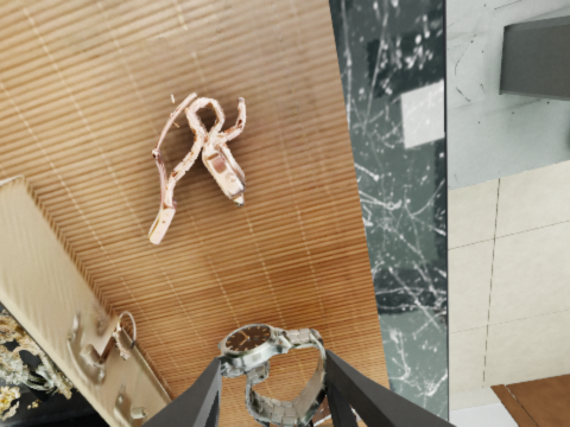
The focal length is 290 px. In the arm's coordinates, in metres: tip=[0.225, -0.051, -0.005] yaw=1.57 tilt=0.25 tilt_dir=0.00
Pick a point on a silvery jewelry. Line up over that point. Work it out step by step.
Silvery jewelry: at (14, 376)
Going straight down, the gripper lands at: (269, 317)
Offset right in the image ≈ -0.135 m
Offset up in the image ≈ -0.015 m
Image right, in the arm's axes = (cos(yaw), sin(yaw)) = (cos(1.57), sin(1.57)) = (0.001, 1.000)
Image up, in the arm's axes = (-sin(yaw), cos(yaw)) = (-1.000, 0.001)
Move = offset right * image right + offset up * image up = -0.135 * (0.001, 1.000) + (-0.015) * (-1.000, 0.001) = (0.015, -0.135) m
Goal = tip + move = (0.225, -0.051) + (0.015, -0.135) = (0.240, -0.186) m
Distance to move = sqrt(0.015^2 + (-0.135)^2) = 0.136 m
Lined up already (within 0.02 m)? 0.136 >= 0.02, so no
